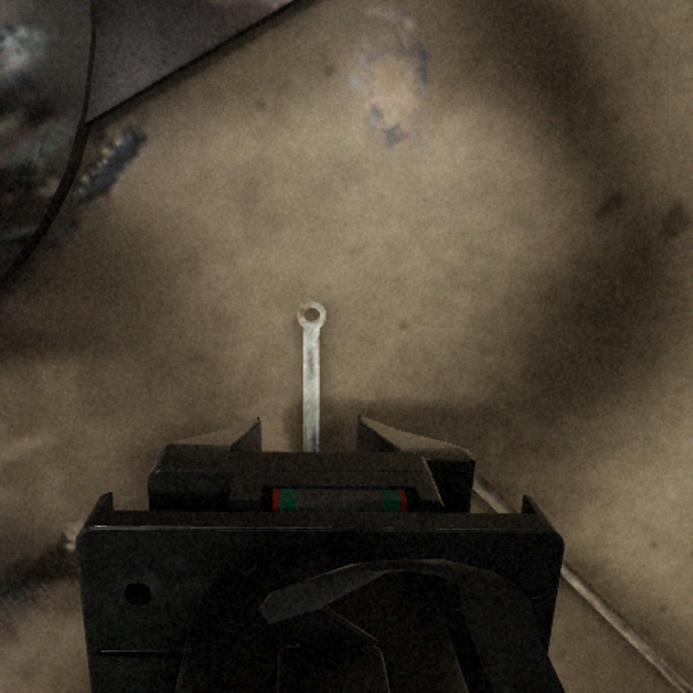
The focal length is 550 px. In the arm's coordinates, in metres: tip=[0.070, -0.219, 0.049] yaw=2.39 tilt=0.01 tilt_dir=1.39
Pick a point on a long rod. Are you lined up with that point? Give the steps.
Long rod: at (570, 576)
Where the gripper would land: (305, 400)
Gap right in the picture ≈ 0.128 m
Gap up in the picture ≈ -0.090 m
Picture right, in the arm's axes = (cos(yaw), sin(yaw)) = (cos(2.39), sin(2.39)) = (-0.731, 0.683)
Picture up, in the arm's axes = (-sin(yaw), cos(yaw)) = (-0.683, -0.731)
Move = gap right × picture right + gap up × picture up = 0.128 × (-0.731, 0.683) + (-0.090) × (-0.683, -0.731) = (-0.032, 0.153) m
Target = tip + move = (0.070, -0.219) + (-0.032, 0.153) = (0.038, -0.066) m
Distance to move = √((-0.032)² + 0.153²) = 0.156 m
Lined up (within 0.02 m)? 0.156 ≥ 0.02, so no
